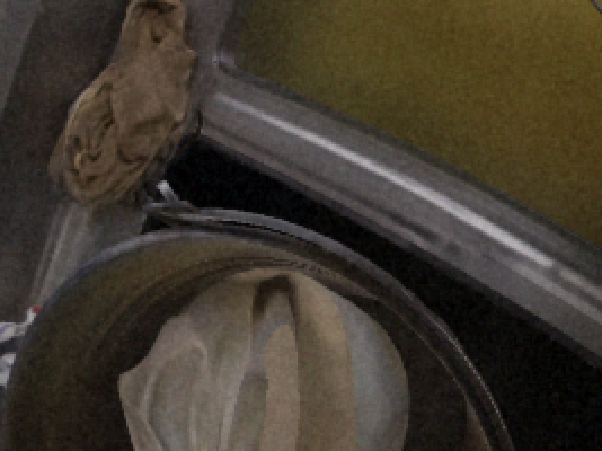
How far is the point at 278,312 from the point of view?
0.285m

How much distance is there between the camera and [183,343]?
34.4 cm

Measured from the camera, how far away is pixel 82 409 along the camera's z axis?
1.269 feet

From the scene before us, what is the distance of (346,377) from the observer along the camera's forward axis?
21.4cm

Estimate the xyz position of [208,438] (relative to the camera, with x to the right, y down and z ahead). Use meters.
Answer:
(-0.045, 0.110, 0.296)

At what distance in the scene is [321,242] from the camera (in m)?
0.252

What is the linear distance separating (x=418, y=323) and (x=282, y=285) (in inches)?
2.55

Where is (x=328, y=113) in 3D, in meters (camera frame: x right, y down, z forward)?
(0.019, -0.073, 0.398)

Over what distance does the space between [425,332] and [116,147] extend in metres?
0.265

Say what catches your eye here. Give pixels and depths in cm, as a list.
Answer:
- beige rag (152,102): 40.5 cm
- sink basin (242,10): 42.6 cm

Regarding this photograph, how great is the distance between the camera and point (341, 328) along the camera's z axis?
0.226m

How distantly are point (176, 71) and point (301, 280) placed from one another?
0.727 feet

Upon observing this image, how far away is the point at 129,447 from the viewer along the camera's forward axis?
42.7 centimetres

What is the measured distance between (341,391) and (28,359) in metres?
0.218

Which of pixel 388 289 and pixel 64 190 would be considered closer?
pixel 388 289

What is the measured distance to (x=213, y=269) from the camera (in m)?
0.365

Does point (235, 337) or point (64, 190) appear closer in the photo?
point (235, 337)

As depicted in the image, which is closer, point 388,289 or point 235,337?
point 388,289
